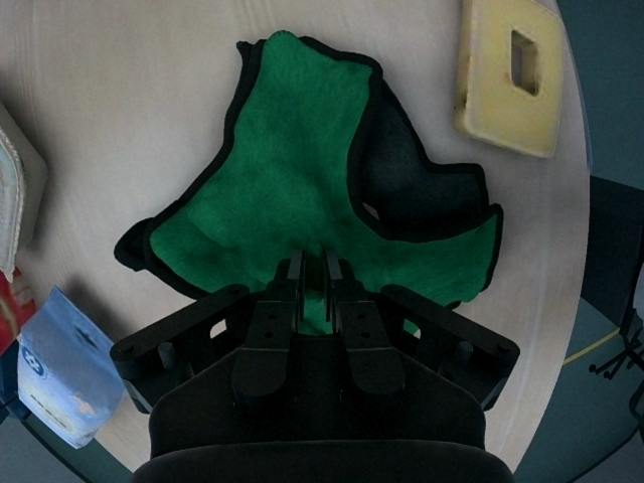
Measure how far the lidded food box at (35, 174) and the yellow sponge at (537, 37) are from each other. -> 14.6 inches
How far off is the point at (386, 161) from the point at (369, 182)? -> 0.7 inches
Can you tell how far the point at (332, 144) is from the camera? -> 5.6 inches
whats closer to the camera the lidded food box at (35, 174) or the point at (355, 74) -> the point at (355, 74)
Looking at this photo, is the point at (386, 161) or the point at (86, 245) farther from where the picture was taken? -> the point at (86, 245)
